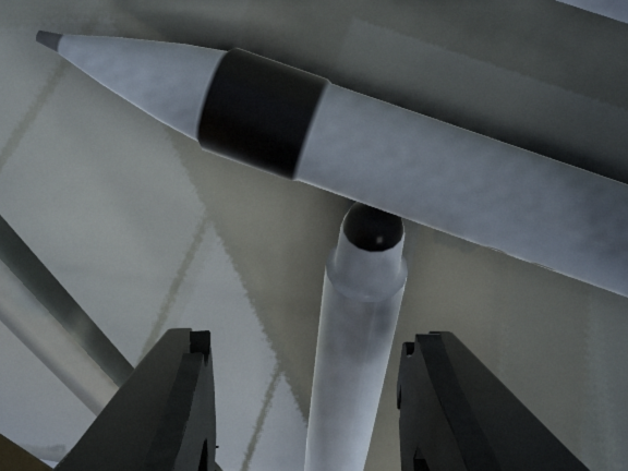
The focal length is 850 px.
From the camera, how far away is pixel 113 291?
130 mm

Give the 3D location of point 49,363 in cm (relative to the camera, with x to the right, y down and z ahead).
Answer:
(-4.8, 2.3, 15.3)

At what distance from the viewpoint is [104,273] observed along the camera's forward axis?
4.98 inches

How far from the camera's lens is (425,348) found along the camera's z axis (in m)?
0.09

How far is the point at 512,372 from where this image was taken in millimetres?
116

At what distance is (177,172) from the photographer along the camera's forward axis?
10.2 centimetres

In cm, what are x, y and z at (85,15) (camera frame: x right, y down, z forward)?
(-2.3, -2.2, 8.5)

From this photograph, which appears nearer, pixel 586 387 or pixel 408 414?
pixel 408 414

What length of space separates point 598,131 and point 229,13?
0.04 meters

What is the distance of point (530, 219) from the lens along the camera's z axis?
0.253 feet

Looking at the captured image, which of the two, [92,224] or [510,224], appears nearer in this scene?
[510,224]

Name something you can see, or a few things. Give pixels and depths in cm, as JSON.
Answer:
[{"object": "pen", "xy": [334, 415], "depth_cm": 12.0}]

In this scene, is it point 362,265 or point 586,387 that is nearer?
point 362,265

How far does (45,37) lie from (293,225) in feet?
0.12

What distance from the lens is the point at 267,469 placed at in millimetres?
172

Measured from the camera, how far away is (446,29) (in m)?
0.07

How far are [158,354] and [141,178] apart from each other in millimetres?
27

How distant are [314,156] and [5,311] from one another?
8.3cm
